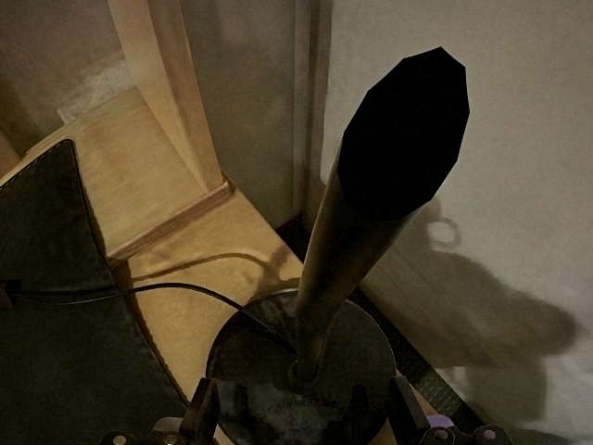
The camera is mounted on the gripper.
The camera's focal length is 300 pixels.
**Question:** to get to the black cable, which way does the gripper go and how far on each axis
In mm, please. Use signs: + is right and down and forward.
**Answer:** [-248, -18, 30]

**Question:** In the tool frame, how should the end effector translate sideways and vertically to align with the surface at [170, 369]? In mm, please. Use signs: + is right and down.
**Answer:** [-92, 27]

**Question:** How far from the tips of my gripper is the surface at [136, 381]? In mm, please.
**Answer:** 125

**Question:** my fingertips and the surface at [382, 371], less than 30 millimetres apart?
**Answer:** no

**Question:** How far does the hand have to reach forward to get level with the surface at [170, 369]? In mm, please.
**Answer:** 40

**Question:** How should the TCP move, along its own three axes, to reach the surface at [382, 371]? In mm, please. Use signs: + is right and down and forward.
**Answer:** [49, 14, 26]

